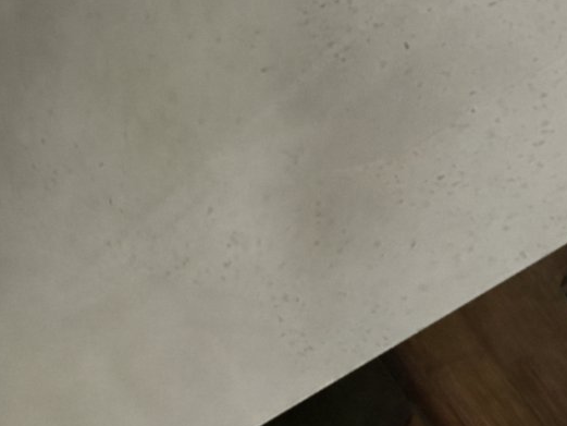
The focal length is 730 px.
Relative to the camera, pixel (167, 312) is deeper than pixel (564, 4) by seventeen centimetres.
When pixel (134, 380) and pixel (316, 186) are compared by distance to the camera, the closer is pixel (316, 186).
The z-distance from the camera to pixel (65, 213) is fifty-six centimetres.
In the comparison between pixel (68, 186) and pixel (404, 46), the closer to the camera is pixel (404, 46).
The 3D distance between pixel (65, 213) and pixel (404, 46) comes to twenty-nine centimetres.
From pixel (316, 186) to pixel (68, 186) it is twenty centimetres.
